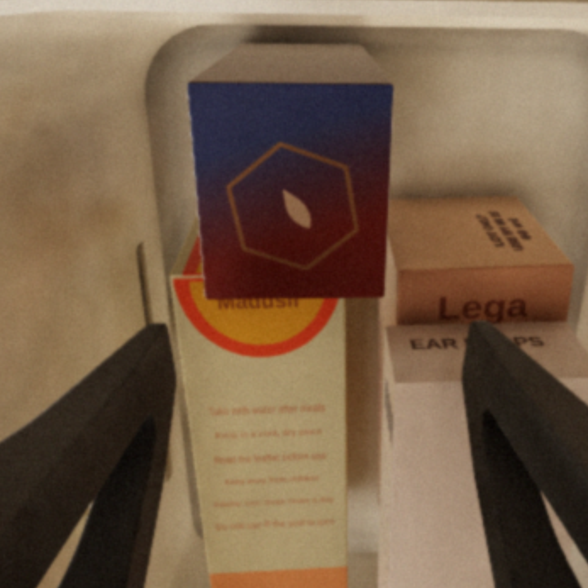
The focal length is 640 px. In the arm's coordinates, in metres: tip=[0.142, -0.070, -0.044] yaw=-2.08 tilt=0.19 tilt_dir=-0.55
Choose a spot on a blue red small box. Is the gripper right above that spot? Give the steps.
Blue red small box: pixel (255, 131)
Where the gripper would land: (319, 290)
Error right in the image ~ -0.012 m
Error up in the image ~ 0.033 m
Image right, in the arm's axes = (cos(yaw), sin(yaw)) = (cos(-2.08), sin(-2.08)) = (-0.487, -0.873)
Image up, in the arm's axes = (-sin(yaw), cos(yaw)) = (0.873, -0.487)
Move = error right * image right + error up * image up = -0.012 * (-0.487, -0.873) + 0.033 * (0.873, -0.487) = (0.035, -0.006) m
Goal = tip + move = (0.142, -0.070) + (0.035, -0.006) = (0.177, -0.076) m
Distance to move = sqrt(0.035**2 + (-0.006)**2) = 0.036 m
Lined up (within 0.02 m)? 0.036 >= 0.02, so no
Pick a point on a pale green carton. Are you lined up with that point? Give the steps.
Pale green carton: pixel (239, 385)
Where the gripper would land: (319, 290)
Error right in the image ~ -0.023 m
Error up in the image ~ -0.049 m
Image right, in the arm's axes = (cos(yaw), sin(yaw)) = (cos(-2.08), sin(-2.08)) = (-0.487, -0.873)
Image up, in the arm's axes = (-sin(yaw), cos(yaw)) = (0.873, -0.487)
Move = error right * image right + error up * image up = -0.023 * (-0.487, -0.873) + (-0.049) * (0.873, -0.487) = (-0.032, 0.044) m
Goal = tip + move = (0.142, -0.070) + (-0.032, 0.044) = (0.110, -0.026) m
Distance to move = sqrt((-0.032)**2 + 0.044**2) = 0.054 m
Lined up (within 0.02 m)? 0.054 >= 0.02, so no
